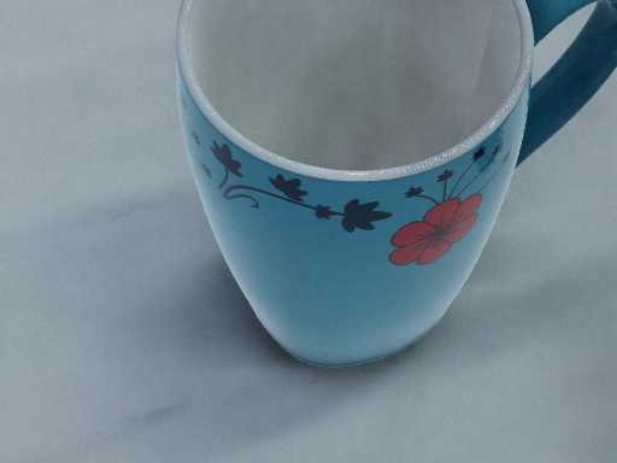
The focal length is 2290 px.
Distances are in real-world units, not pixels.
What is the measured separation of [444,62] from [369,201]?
0.080 metres

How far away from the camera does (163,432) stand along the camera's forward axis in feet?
1.926

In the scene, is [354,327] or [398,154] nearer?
[354,327]

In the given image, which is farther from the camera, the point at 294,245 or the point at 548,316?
the point at 548,316

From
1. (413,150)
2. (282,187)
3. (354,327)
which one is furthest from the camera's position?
(413,150)

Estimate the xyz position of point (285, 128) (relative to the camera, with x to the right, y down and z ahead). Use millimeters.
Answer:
(-6, -27, 600)

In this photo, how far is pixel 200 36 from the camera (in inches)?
21.46

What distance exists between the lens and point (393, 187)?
50.6 centimetres

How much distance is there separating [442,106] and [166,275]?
8.9cm

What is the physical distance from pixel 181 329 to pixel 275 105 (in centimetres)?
6.5

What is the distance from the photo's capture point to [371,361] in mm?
597

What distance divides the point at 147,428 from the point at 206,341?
0.098ft

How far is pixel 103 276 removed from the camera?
2.013ft

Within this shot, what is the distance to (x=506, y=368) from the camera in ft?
1.964

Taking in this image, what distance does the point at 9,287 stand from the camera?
0.611m

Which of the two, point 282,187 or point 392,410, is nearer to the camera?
point 282,187

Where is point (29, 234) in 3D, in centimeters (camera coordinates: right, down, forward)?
(-7.6, 0.1, 62.1)

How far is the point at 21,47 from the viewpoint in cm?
65.7

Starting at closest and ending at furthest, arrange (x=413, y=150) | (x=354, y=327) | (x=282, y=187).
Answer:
(x=282, y=187) → (x=354, y=327) → (x=413, y=150)

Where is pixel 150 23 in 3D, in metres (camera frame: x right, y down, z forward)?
(-0.046, -0.060, 0.662)

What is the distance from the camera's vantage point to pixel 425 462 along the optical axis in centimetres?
58.3

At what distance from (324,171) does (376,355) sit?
10.2 cm

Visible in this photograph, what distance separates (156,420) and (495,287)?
0.098 m
